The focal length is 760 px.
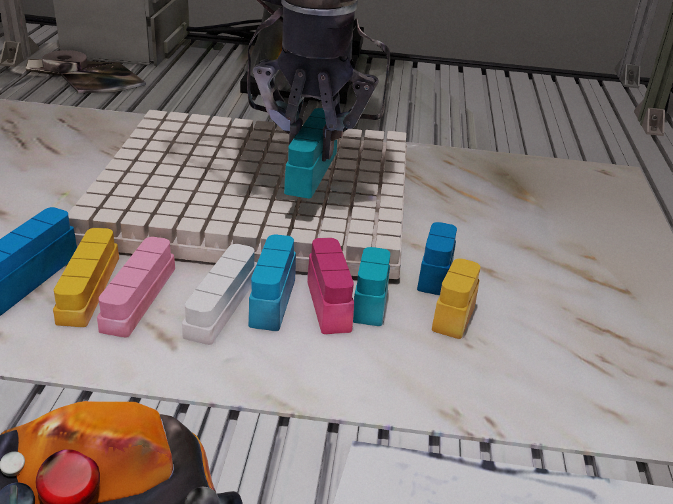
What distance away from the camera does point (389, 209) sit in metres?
0.907

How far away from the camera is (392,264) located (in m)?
0.840

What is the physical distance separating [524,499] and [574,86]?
1018 millimetres

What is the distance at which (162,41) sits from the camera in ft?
4.598

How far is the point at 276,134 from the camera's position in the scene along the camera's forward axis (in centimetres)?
107.2

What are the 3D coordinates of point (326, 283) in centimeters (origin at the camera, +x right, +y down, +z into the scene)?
(-0.9, 3.1, 74.9)

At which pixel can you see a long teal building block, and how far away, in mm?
(300, 157), 830 mm

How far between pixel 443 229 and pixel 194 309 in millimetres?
295

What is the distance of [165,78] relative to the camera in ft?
4.420

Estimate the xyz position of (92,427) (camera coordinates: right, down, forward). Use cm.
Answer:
(-15.4, 11.1, 47.8)

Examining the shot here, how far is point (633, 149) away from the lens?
4.085ft

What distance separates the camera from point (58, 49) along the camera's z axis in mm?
1452

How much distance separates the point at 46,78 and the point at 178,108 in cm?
26.8

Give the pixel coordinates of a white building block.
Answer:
(221, 298)

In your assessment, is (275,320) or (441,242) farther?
(441,242)

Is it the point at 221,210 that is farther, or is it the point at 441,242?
the point at 221,210

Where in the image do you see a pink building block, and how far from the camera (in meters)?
[132, 304], 0.750 meters

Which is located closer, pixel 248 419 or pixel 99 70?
pixel 248 419

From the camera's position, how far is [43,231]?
0.797 m

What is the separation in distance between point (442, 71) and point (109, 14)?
0.625 metres
